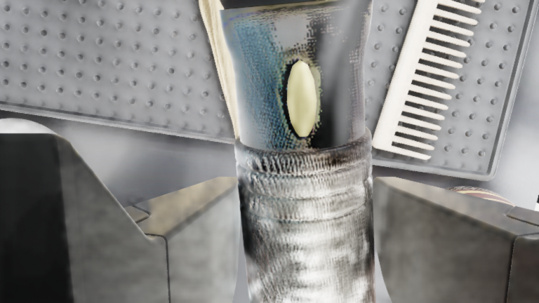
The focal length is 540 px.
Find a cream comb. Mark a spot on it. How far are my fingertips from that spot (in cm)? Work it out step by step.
Where the fingertips would meet: pixel (296, 205), depth: about 10.9 cm
Cream comb: pixel (387, 116), depth: about 24.0 cm
Ahead = object depth - fingertip depth = 24.0 - 10.9 = 13.1 cm
Right of the fingertips: about 4.7 cm
Down from the fingertips: about -2.7 cm
Total distance = sqrt(ahead^2 + right^2 + down^2) = sqrt(13.1^2 + 4.7^2 + (-2.7)^2) = 14.2 cm
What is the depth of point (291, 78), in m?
0.084
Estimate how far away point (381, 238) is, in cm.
9.8
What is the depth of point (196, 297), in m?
0.069
